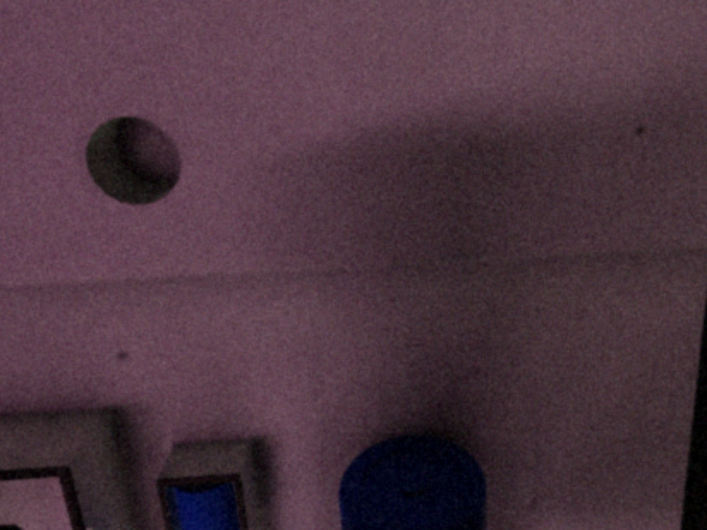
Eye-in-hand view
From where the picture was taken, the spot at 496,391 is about 6.3 inches away.
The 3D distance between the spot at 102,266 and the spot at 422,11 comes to 3.1 inches.
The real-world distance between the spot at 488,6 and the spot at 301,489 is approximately 4.9 inches.
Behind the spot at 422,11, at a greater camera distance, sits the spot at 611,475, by 2.2 inches.
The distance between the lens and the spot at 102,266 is 5.3 inches.
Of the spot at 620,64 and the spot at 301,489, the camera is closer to the spot at 620,64.
